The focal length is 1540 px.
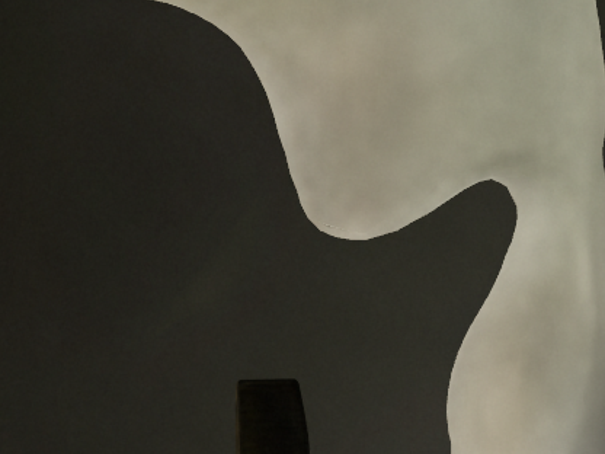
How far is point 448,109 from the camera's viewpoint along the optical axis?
15.4 centimetres

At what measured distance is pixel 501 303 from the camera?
0.147 metres

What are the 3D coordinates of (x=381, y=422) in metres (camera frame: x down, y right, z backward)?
(0.061, 0.025, -0.487)

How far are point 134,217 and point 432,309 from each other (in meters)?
0.096

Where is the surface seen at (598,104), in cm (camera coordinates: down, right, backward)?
(-1.3, 3.0, -16.0)

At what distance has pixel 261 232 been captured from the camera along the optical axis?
1.532 ft

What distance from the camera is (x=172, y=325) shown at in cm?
47.2

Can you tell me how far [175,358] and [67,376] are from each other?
0.034 metres

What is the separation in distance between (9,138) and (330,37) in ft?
1.032

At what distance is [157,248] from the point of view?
46.5cm

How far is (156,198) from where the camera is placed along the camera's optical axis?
461 millimetres

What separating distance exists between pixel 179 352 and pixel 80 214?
0.174 ft

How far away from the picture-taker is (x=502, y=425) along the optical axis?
150 millimetres

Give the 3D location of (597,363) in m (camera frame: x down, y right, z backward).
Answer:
(0.014, 0.030, -0.161)

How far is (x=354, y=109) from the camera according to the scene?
152 millimetres

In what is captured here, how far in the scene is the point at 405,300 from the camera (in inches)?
18.79
